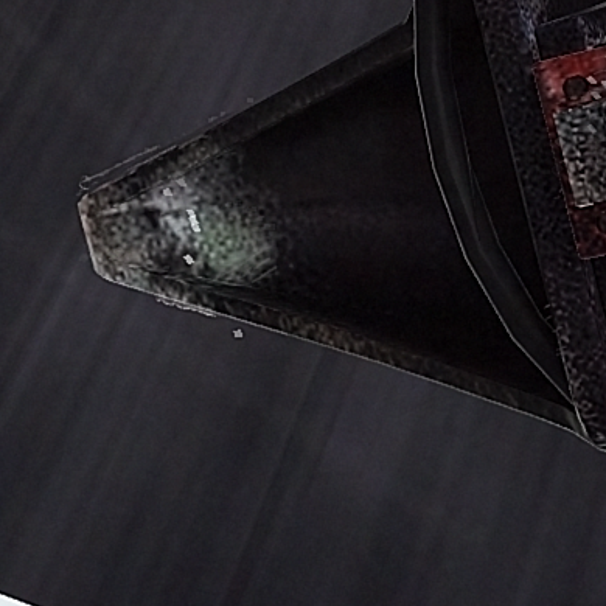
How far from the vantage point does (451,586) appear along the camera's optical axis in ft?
5.702

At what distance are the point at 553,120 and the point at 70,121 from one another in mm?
1550

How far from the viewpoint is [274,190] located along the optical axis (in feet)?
1.443

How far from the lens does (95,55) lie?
1979mm

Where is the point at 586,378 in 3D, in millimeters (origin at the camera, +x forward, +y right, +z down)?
(392, 28, 7)

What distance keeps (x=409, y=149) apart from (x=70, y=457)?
1.309 m

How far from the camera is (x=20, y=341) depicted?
1.783m

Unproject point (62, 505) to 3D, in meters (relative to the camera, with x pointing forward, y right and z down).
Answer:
(1.703, -0.104, 0.088)

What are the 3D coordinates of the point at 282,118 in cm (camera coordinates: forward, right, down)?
(42.9, -0.2, -2.0)

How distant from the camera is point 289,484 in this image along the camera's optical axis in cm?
176.0

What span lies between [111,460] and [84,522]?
0.152ft

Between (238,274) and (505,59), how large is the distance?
66mm

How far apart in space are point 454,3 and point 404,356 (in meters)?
0.039

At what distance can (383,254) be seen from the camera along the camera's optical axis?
1.422 feet

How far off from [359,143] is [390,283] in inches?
0.62

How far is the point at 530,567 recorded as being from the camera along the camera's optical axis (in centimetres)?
176.5

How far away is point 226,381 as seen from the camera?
5.919 ft

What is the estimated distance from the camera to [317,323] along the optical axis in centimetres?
43.1
